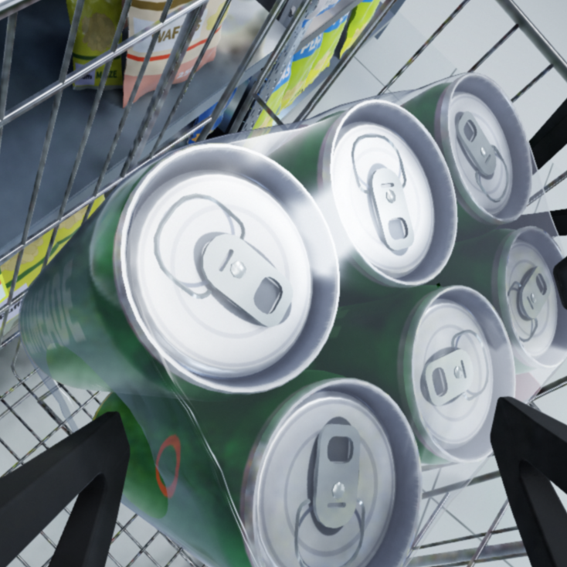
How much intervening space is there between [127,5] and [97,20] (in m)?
0.385

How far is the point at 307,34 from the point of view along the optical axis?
908mm

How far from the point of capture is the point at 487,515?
3.903ft

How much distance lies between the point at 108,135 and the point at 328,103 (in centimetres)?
118.7

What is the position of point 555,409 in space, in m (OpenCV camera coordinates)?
(0.879, 0.411, 1.483)

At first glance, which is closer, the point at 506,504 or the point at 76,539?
the point at 76,539

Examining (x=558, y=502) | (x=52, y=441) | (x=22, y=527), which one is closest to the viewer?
(x=22, y=527)

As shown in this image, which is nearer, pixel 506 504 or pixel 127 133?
pixel 506 504

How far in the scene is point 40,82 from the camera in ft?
1.826

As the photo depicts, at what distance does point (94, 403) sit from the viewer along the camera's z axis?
0.892 meters

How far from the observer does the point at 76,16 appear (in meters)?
0.186

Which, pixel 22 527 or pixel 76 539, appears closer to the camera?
pixel 22 527

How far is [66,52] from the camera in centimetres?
19.7

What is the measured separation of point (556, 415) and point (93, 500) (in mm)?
1695

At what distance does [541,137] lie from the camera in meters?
0.210

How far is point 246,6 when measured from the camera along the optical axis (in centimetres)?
79.2

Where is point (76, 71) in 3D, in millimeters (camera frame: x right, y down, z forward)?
(-91, -92, 210)

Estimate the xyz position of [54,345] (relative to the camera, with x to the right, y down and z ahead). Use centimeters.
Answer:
(-6.8, 1.9, 13.7)

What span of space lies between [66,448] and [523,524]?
97mm

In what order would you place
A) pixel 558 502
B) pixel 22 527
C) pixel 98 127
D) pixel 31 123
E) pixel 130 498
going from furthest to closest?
pixel 98 127 > pixel 31 123 > pixel 130 498 > pixel 558 502 > pixel 22 527

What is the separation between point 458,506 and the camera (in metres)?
1.162

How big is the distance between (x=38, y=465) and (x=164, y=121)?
592 mm

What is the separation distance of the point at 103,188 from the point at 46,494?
0.268 metres
